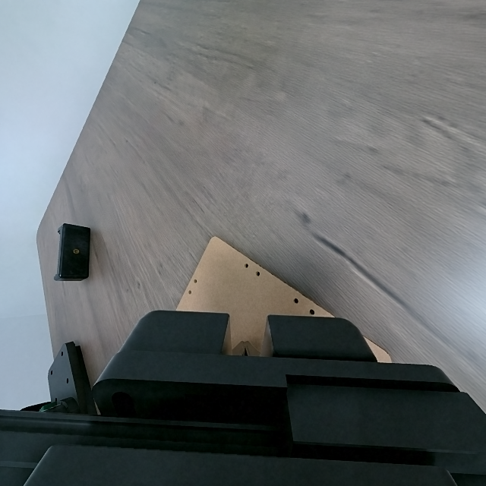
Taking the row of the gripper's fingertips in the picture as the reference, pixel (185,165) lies above it.
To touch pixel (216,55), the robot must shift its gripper 1.5 inches left, 8.7 inches up and 7.4 inches forward.
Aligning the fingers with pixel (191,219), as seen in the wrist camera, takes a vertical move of 2.4 inches up.
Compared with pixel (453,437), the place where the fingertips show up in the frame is higher.
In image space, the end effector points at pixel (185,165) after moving up.
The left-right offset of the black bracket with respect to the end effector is 10.0 inches left.
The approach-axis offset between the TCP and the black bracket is 5.9 inches.
